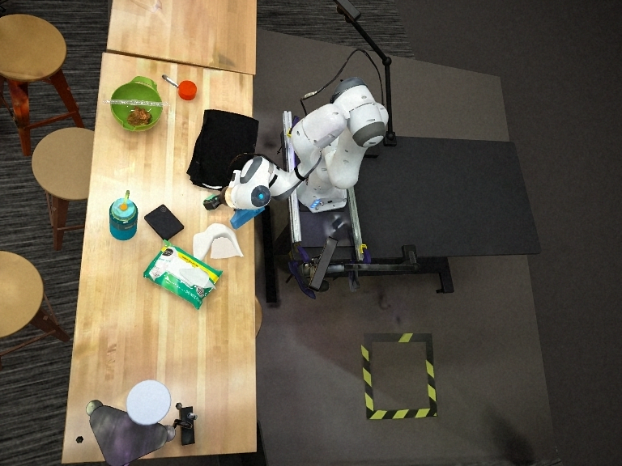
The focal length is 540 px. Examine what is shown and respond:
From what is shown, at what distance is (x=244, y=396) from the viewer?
6.164ft

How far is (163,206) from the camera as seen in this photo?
200.4 cm

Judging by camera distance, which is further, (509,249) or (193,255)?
(509,249)

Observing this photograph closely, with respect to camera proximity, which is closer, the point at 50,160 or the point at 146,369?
the point at 146,369

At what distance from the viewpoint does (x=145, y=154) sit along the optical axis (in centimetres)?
206.3

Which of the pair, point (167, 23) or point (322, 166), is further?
point (167, 23)

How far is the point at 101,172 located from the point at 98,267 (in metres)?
0.36

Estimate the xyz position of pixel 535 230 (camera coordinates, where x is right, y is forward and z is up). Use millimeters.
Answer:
(1068, 2590, 10)

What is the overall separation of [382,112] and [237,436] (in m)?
1.17

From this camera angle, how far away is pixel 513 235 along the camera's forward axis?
2.54 meters

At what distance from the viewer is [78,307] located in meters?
1.81

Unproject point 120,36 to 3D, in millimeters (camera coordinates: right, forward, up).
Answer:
(-769, 2198, 796)

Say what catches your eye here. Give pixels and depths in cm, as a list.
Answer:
- black portable drive (156, 218): 197.5 cm

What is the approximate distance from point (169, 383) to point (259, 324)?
22.44 inches

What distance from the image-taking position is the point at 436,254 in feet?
7.81

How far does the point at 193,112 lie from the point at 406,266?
1.04 metres

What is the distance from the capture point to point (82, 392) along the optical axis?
1728mm

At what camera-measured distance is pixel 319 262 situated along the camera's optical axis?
65.34 inches
